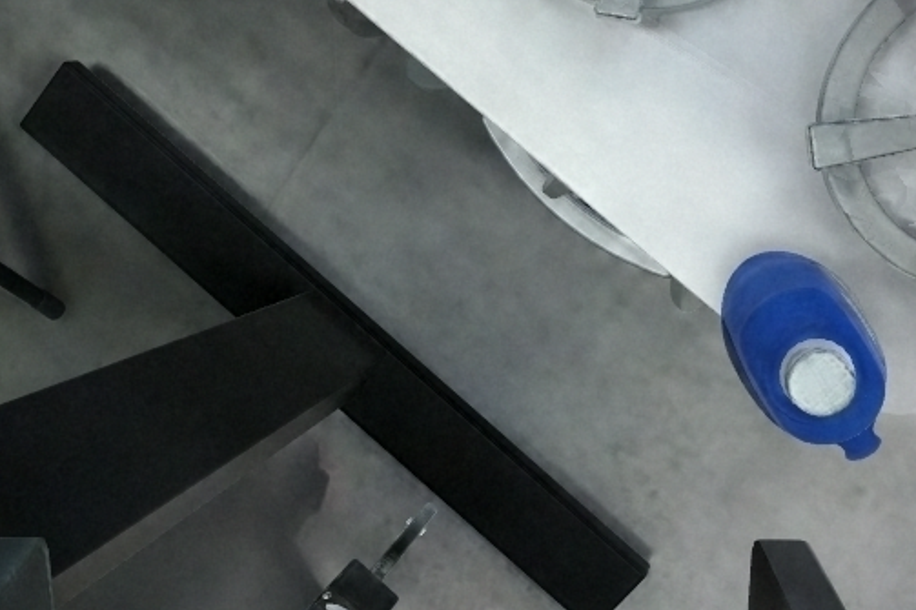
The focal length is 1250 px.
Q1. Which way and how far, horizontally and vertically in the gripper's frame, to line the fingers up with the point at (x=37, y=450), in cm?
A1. left: 17.8 centimetres / down: 11.8 centimetres

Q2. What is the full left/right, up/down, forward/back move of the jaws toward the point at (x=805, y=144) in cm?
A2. right: 13.9 centimetres / up: 1.2 centimetres / forward: 34.6 centimetres

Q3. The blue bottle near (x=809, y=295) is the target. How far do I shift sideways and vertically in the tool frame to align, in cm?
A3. right: 11.8 centimetres / down: 2.5 centimetres

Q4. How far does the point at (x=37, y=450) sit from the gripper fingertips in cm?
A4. around 40.8 centimetres

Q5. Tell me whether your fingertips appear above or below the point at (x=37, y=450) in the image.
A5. below

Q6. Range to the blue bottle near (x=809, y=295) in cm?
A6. around 41.3 centimetres

